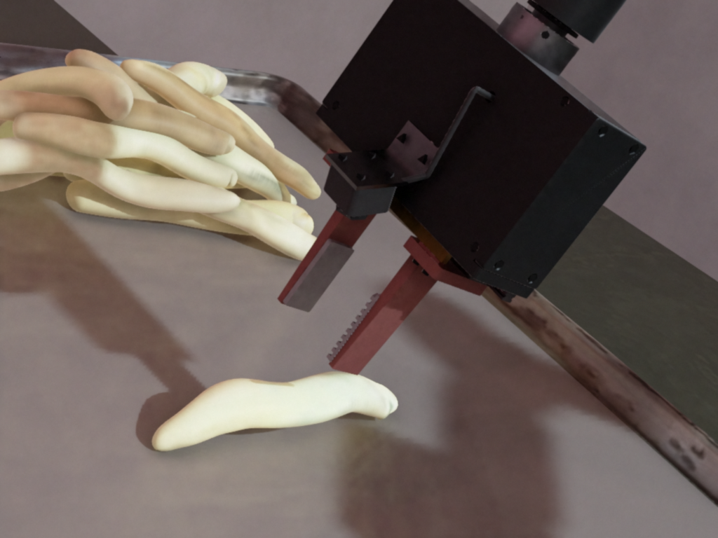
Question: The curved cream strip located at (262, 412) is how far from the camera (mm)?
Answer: approximately 664 mm

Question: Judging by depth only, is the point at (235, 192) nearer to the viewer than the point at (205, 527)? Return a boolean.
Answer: false

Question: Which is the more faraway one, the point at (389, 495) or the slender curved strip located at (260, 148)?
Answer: the slender curved strip located at (260, 148)

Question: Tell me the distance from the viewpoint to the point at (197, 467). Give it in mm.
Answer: approximately 653 mm

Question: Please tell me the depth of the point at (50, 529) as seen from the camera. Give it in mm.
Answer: approximately 580 mm

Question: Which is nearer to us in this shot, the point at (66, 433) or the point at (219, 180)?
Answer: the point at (66, 433)

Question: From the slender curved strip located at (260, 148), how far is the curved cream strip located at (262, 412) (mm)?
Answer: approximately 305 mm

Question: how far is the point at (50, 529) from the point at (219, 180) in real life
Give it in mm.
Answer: approximately 346 mm

